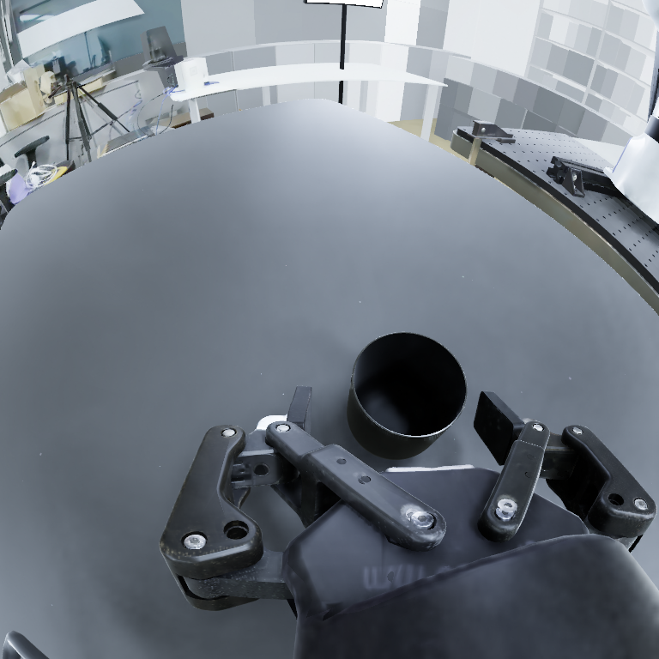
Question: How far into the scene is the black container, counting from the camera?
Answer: The distance between the lens and the black container is 183 mm.

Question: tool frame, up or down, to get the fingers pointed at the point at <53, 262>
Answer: For pointing at the point at <53, 262>, the required vertical shift in the gripper's own frame is up.

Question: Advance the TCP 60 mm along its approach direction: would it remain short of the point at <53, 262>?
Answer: yes

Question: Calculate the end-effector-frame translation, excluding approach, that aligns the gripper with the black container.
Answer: The in-plane displacement between the gripper axis and the black container amounts to 10 mm to the right and 1 mm up.

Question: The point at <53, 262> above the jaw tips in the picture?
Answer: Yes.

